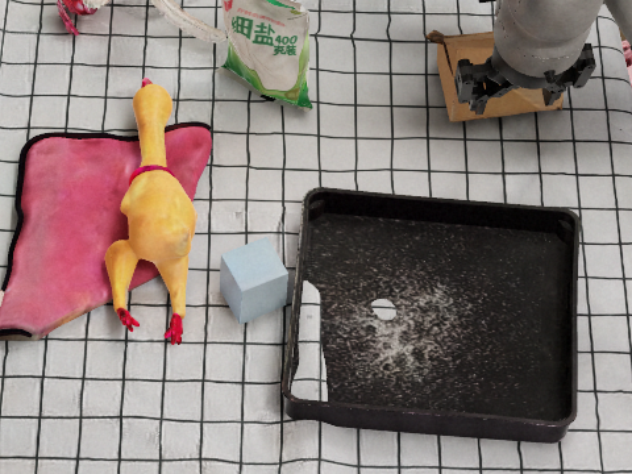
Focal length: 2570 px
[INFO] point (462, 395) observed depth: 2.47 meters
[INFO] the orange rubber chicken at (157, 210) distance from the black tray at (491, 348): 0.35 meters
[INFO] point-to-point distance point (394, 332)–the light blue cube at (245, 277): 0.16 meters
[INFO] camera depth of the light blue cube at (245, 277): 2.50 meters
[INFO] the black tray at (491, 348) depth from viewpoint: 2.51 meters
[INFO] straight-line distance point (17, 336) to point (462, 395): 0.44 meters
